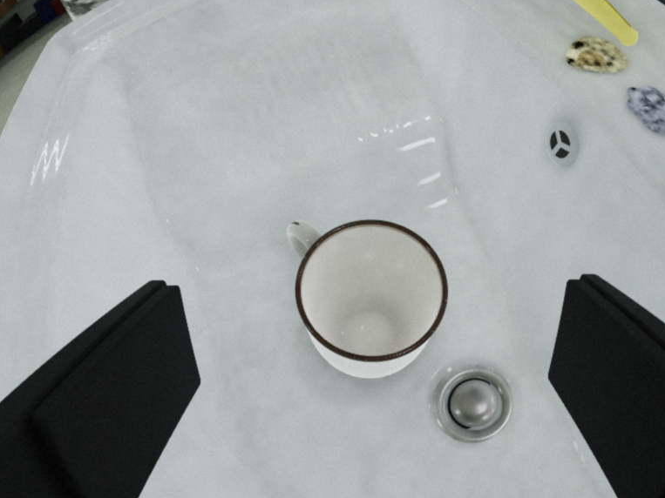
[request] Determine whether the spot at (222, 407) is positioned at a distance of less than 11 cm from the camera.
A) No
B) Yes
[reply] A
[request] What distance is the white cup @ (348, 299) from the camera at?
A) 15 cm
B) 28 cm
[reply] B
[request] How far is the spot at (152, 290) from me, looking through this camera?
A) 1 cm
B) 2 cm
C) 4 cm
D) 7 cm
[reply] D
